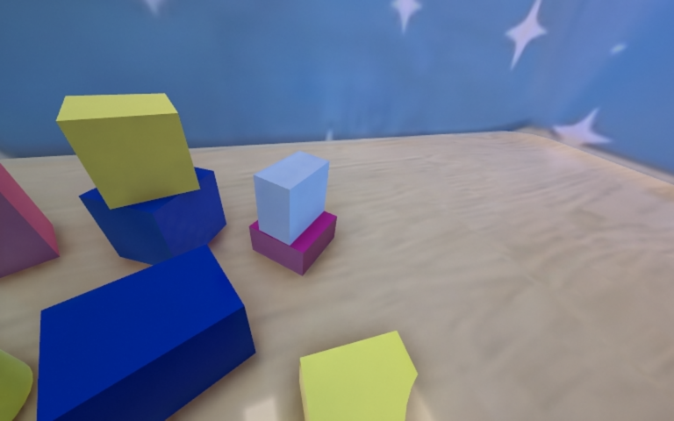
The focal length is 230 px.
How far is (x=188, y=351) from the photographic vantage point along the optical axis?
56 mm

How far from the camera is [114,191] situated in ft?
0.26

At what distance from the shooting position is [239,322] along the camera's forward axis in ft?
0.21

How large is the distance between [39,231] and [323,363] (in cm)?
12.5

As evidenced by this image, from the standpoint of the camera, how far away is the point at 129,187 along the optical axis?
3.17 inches

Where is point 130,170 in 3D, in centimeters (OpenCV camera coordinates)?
(-6.9, -1.3, 7.8)

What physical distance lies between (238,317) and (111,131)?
0.07 m

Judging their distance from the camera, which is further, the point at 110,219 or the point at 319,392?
the point at 110,219

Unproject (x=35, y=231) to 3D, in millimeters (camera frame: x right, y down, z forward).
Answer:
(-118, 8, 91)

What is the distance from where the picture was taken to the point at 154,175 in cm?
8.3

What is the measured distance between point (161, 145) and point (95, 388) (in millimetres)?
68

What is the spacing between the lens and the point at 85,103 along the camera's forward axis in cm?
7.5

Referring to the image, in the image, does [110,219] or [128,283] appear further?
[110,219]

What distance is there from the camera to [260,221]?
0.330ft

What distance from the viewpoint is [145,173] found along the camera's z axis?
0.266ft

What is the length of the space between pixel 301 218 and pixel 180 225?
0.162 ft

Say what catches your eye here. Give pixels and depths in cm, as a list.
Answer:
- yellow block (147, 152): 7.8 cm
- light blue rectangular block (291, 189): 8.3 cm
- magenta block (266, 245): 10.8 cm
